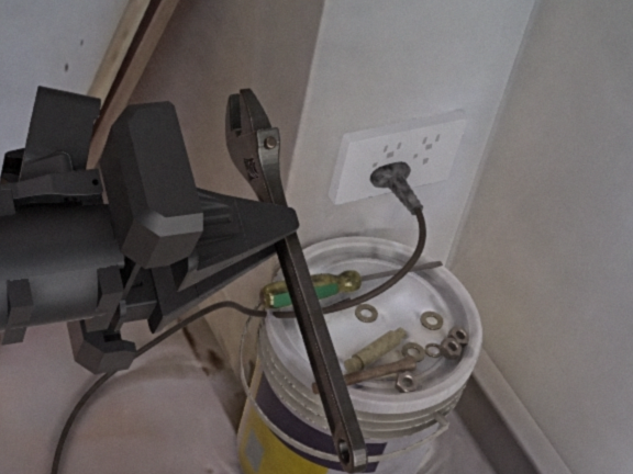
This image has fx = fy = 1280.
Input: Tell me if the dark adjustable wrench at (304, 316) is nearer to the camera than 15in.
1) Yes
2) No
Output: 2
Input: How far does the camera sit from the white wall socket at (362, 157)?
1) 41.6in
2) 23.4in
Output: 1
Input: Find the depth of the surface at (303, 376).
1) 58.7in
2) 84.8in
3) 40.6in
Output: 3
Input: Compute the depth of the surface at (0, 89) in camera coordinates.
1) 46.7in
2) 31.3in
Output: 1
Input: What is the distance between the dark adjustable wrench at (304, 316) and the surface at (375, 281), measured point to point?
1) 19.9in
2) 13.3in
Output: 1
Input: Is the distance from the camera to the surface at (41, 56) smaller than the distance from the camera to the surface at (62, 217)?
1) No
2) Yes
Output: 1
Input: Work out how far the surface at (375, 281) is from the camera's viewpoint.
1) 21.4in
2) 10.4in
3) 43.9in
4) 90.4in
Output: 3
